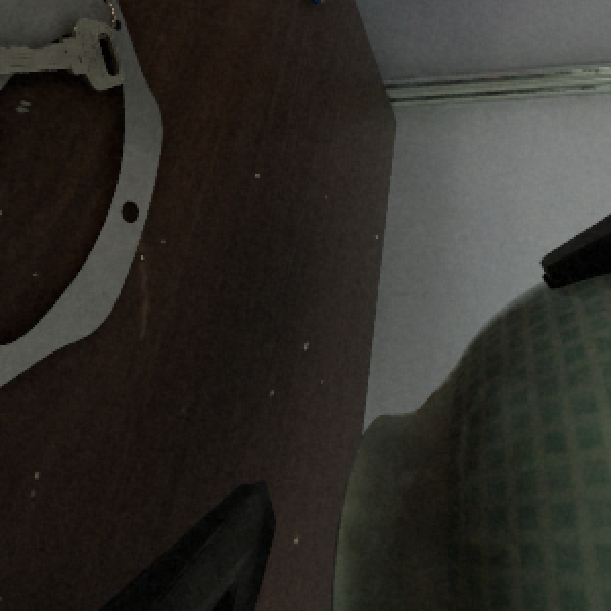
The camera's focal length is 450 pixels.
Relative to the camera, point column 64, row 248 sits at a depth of 0.19 metres.
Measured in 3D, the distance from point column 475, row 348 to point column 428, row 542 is 0.03 metres.
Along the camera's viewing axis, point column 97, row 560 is 0.22 metres out.
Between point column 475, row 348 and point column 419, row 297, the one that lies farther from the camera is point column 419, row 297.
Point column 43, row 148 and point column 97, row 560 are 0.16 metres apart.
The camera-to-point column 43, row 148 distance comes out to 0.18 metres.
